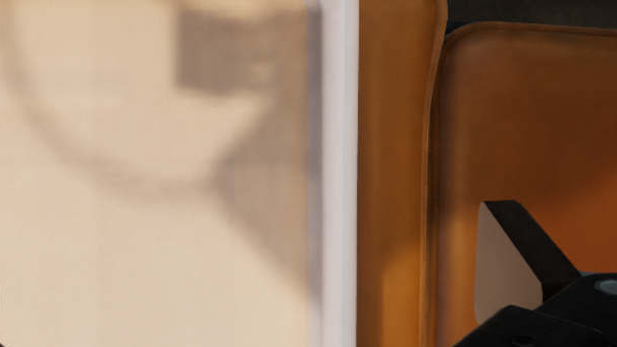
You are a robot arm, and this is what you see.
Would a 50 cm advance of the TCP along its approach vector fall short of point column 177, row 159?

no

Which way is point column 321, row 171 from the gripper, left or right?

right

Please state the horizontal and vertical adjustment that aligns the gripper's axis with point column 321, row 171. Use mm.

right 34 mm, down 62 mm

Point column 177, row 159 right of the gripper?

no

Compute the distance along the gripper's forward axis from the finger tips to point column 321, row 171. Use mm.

240 mm

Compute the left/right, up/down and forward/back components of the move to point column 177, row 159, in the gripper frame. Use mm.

left 31 mm, down 60 mm, forward 252 mm

